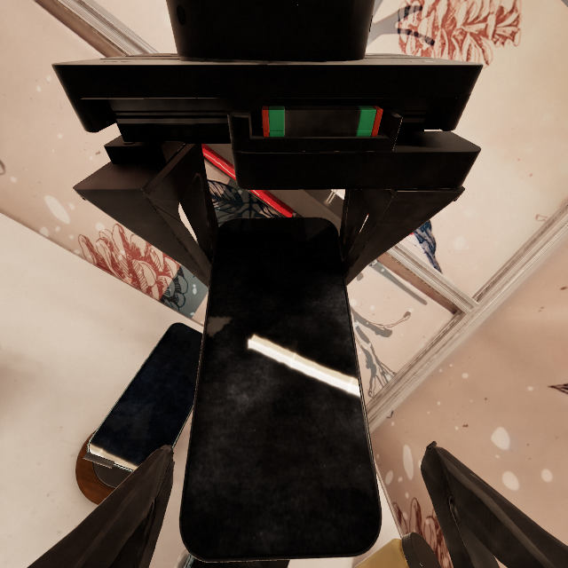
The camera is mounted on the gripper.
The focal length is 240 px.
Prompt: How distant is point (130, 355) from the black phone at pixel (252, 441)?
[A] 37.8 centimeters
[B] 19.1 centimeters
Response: [A] 37.8 centimeters

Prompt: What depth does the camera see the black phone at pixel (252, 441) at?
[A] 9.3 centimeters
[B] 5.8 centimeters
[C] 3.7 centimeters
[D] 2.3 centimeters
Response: [A] 9.3 centimeters

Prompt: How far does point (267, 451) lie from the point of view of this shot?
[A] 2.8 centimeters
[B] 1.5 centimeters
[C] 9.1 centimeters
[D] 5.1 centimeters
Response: [C] 9.1 centimeters

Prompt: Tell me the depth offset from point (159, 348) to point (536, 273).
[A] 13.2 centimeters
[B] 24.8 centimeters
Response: [B] 24.8 centimeters

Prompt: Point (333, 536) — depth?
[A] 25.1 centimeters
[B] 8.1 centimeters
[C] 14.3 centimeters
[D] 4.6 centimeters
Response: [B] 8.1 centimeters

